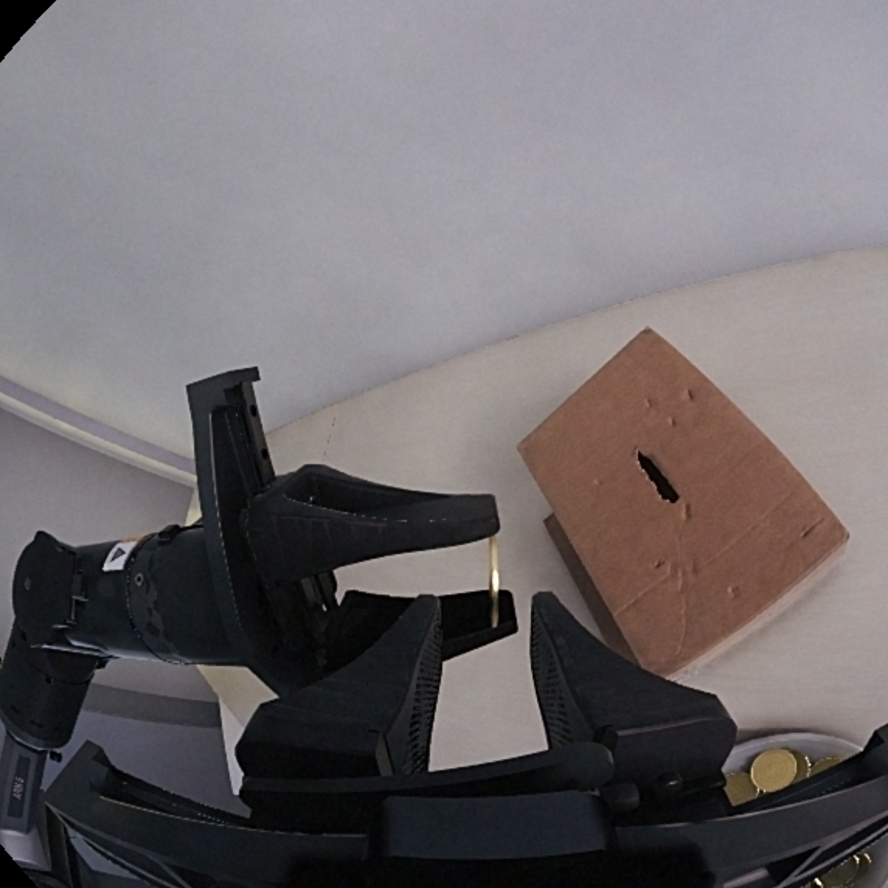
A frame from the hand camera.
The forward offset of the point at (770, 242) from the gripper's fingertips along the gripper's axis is 9 inches.
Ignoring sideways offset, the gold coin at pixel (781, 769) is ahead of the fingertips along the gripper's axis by 1 inch.
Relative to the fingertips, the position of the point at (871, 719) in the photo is lower.
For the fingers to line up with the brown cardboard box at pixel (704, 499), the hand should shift 5 inches to the right.
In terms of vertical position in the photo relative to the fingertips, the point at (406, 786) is further down.
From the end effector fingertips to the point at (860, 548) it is 11 inches.
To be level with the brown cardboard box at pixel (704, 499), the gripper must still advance 4 inches.
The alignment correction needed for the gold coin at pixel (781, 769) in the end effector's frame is 8 inches to the right and 7 inches down.
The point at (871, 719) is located 12 inches from the end effector's fingertips.
